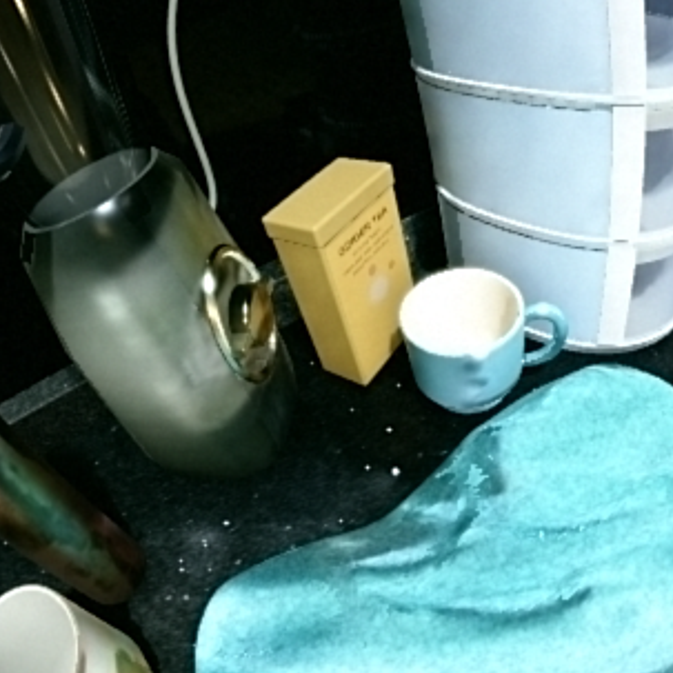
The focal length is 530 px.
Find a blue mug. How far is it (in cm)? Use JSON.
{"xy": [463, 367], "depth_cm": 34.2}
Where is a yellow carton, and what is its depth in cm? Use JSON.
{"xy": [318, 254], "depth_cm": 34.8}
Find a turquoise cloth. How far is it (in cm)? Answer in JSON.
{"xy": [511, 607], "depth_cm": 27.2}
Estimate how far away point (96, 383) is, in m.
0.332
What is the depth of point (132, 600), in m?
0.342
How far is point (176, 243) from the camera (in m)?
0.290
